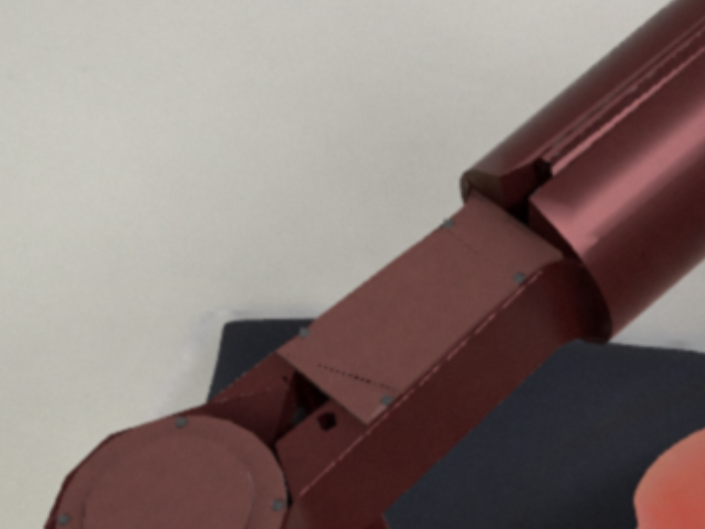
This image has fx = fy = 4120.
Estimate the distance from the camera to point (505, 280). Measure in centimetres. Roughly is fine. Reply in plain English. The depth at point (505, 280) is 108 cm.
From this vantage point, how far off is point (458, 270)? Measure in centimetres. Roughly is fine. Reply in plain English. In camera coordinates, point (458, 270) has a depth of 108 cm.
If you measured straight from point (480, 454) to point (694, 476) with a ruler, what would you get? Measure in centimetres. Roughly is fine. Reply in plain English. In the real scene, point (480, 454) and point (694, 476) are separated by 17 cm, point to point.
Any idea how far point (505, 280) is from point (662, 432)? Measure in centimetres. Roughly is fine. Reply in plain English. The direct distance between point (505, 280) and point (662, 432) works out to 65 cm.
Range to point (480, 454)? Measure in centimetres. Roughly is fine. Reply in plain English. The camera sees point (480, 454) at a depth of 173 cm.
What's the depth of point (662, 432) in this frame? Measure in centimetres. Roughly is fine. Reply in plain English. Point (662, 432) lies at roughly 172 cm from the camera.
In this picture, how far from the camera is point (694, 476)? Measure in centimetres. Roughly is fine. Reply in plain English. In camera coordinates, point (694, 476) has a depth of 158 cm.
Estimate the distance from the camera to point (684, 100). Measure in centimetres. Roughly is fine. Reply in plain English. Judging by eye, point (684, 100) is 109 cm from the camera.
